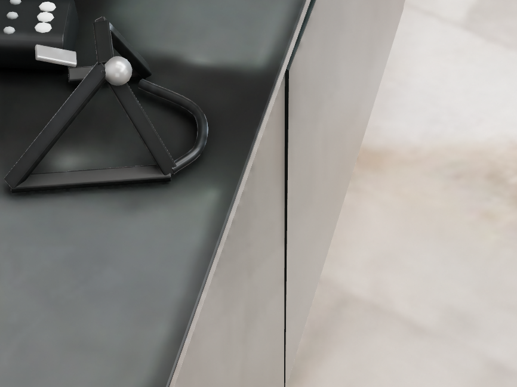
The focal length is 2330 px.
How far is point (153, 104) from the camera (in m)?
1.330
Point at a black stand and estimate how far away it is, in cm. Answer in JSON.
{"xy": [108, 64], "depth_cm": 125.1}
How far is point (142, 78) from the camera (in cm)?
133.9
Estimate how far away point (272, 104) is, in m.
1.349
